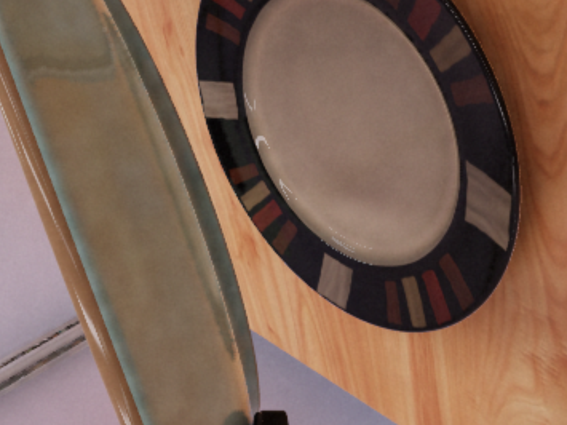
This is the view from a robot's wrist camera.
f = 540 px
Query: Tell me how far into the scene the black-rimmed plate seen at (334,74) sits, measured from the camera.
Result: The scene depth at the black-rimmed plate seen at (334,74) is 275 mm.
Query: I'm wondering how far the black-rimmed plate seen at (334,74) is from pixel (502,406).
Result: The direct distance between pixel (502,406) and the black-rimmed plate seen at (334,74) works out to 203 mm.
Query: Determine whether pixel (299,130) is located at a distance greater than 500 mm from the camera.
Result: no
